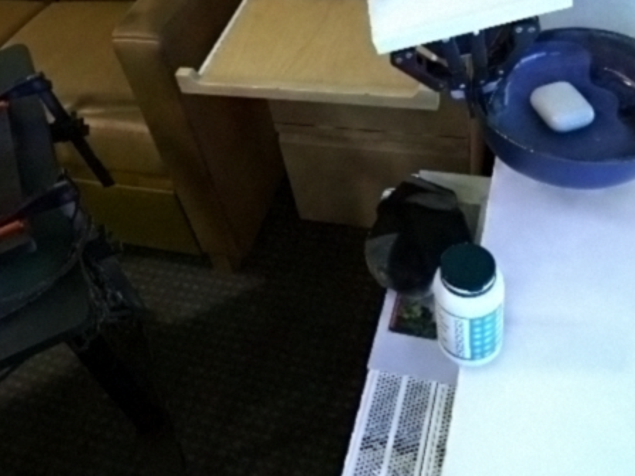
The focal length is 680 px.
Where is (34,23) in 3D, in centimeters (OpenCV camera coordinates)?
(-71.9, -54.6, 167.1)

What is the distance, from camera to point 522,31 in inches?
21.81

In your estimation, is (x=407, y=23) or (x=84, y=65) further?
(x=84, y=65)

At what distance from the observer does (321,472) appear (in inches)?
52.35

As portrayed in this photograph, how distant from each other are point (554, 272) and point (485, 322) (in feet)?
0.42

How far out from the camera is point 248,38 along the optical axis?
1044 millimetres

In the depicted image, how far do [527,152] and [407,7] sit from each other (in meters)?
0.18

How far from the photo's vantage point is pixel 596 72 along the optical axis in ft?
2.21

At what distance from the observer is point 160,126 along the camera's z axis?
1251 mm

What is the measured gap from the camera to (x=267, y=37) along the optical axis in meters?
1.04

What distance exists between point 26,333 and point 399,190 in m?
0.47

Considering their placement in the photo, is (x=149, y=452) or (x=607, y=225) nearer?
(x=607, y=225)

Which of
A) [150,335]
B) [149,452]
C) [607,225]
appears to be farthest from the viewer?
[150,335]

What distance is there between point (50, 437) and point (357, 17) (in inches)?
42.22

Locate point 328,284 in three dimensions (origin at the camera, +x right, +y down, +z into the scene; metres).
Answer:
(0.024, 0.104, 1.593)

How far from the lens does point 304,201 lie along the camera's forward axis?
1.55 metres

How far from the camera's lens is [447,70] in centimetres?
60.7
